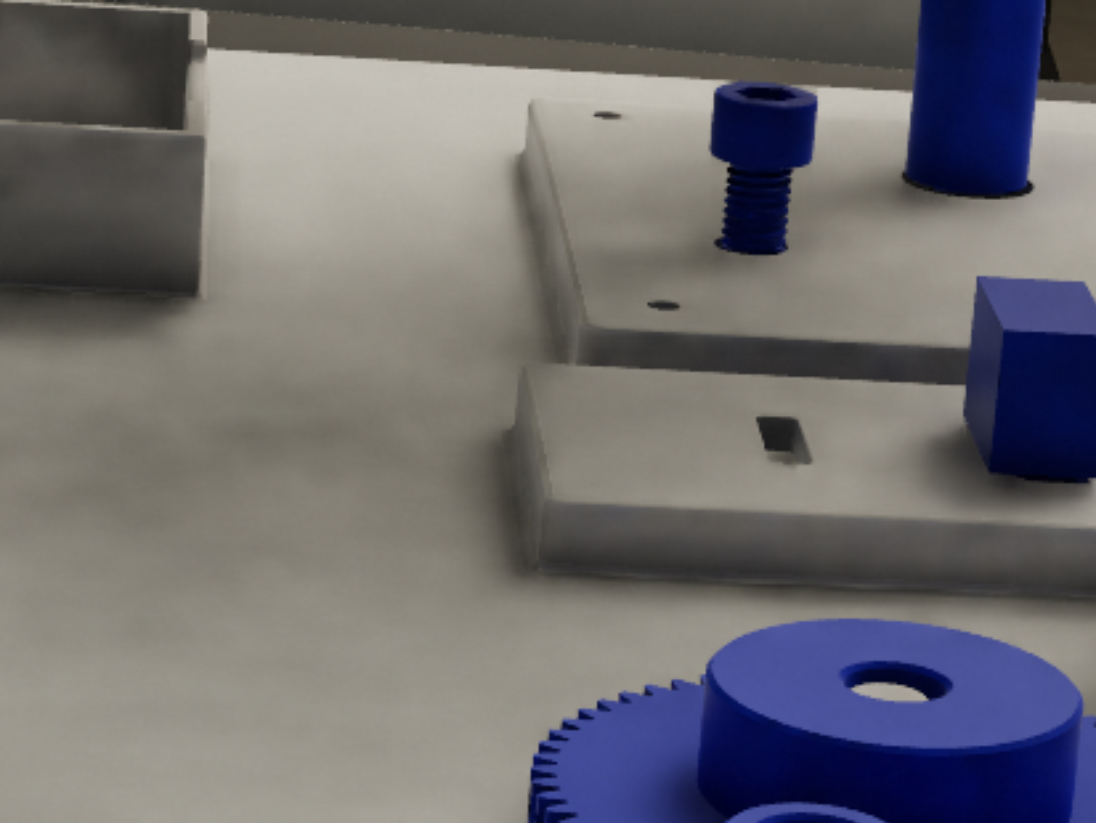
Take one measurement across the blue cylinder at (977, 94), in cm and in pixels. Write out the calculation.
Actual size ~ 1.6 cm
Endpoints: (913, 88), (1034, 101)
Size in the image = sqrt((1034 - 913)**2 + (101 - 88)**2) = 122 px
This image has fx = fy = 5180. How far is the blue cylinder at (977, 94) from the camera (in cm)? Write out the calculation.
Depth = focal length * actual size / size in the image = 5180 * 1.6 / 122 = 67.9 cm
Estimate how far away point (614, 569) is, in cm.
53.7
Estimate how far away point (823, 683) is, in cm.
45.3
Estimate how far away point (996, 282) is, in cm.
56.6
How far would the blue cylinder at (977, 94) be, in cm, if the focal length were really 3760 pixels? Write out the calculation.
Depth = focal length * actual size / size in the image = 3760 * 1.6 / 122 = 49.3 cm
